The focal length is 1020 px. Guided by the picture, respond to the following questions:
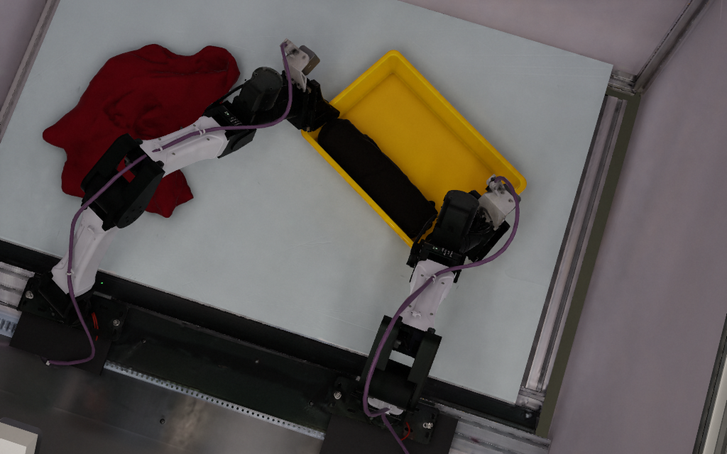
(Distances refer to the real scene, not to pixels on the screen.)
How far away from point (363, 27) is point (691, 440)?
1.243 m

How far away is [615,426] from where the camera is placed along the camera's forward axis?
55.07 inches

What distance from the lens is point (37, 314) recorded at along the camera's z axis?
1916mm

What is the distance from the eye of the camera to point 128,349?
1.914 metres

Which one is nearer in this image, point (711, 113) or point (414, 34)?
point (711, 113)

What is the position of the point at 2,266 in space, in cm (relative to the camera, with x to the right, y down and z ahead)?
(-69.1, 7.5, 195.4)

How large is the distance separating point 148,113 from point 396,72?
493 mm

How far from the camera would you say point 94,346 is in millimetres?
1906

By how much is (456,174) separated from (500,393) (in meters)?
0.427

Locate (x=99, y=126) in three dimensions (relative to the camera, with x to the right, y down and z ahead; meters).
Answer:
(-0.504, -0.191, 1.945)

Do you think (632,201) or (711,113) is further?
(632,201)

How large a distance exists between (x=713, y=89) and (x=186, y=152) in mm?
827

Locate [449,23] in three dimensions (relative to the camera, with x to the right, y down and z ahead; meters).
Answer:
(0.174, -0.412, 2.063)

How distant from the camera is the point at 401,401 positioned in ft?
4.891

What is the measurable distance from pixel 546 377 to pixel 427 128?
1.747 feet

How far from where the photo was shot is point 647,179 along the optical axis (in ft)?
5.648

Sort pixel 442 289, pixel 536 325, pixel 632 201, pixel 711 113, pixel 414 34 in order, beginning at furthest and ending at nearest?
pixel 414 34 → pixel 536 325 → pixel 632 201 → pixel 442 289 → pixel 711 113

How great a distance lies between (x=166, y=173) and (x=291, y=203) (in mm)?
352

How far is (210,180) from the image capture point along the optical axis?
1.990 metres

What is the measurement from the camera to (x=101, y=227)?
5.464 ft

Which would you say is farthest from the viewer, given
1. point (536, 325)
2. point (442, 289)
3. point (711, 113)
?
point (536, 325)

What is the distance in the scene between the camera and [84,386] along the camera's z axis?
1.901 metres
